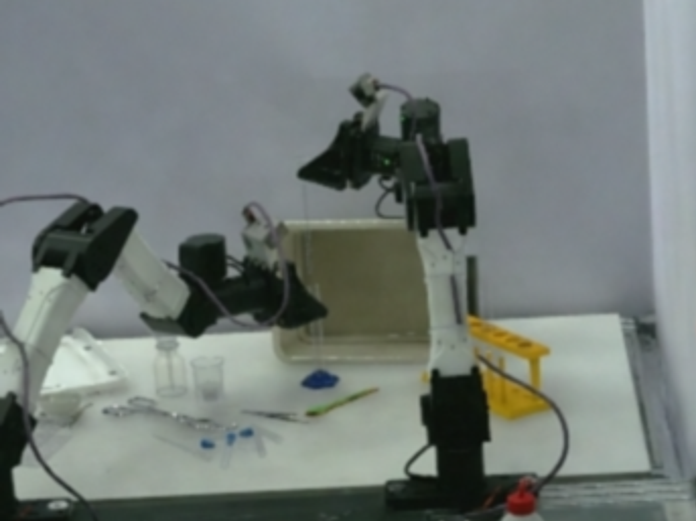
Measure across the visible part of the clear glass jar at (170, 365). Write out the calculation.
Real size ≈ 7.5 cm
Opposite edges: (170, 346), (170, 397)
Size in pixels = 397 − 346 = 51 px
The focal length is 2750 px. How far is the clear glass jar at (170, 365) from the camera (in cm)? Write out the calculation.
Depth = focal length × real size / size in pixels = 2750 × 7.5 / 51 = 404.4 cm
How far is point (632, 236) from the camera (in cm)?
429.8
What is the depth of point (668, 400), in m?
4.050
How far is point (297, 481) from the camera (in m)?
3.685
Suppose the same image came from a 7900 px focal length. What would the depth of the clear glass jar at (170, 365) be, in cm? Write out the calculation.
Depth = focal length × real size / size in pixels = 7900 × 7.5 / 51 = 1161.8 cm
